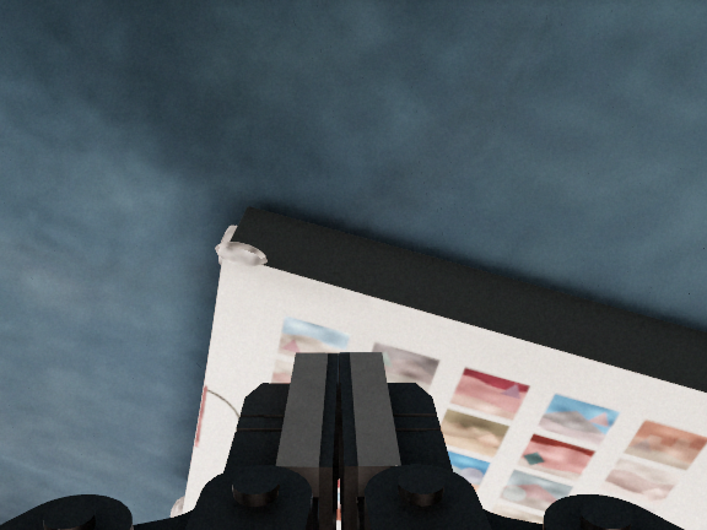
Which of the two, the point at (179, 360) or the point at (518, 420), is further from the camera?
point at (179, 360)
From where this photo was taken, how far away is the point at (209, 284)? (in centimetres) Just the number.
18.9
How far into the scene is the point at (6, 131), counting from the camera? (in centimetres) Just the number.
17.3
How far back from the lens is the point at (130, 339)? (in centimetres) Just the number.
20.4
Between the point at (373, 519) and the point at (636, 59), which is nearer the lens?
point at (373, 519)
how far away is the point at (636, 59) from the point at (130, 339)
(in centimetres) Just the number.
13.1
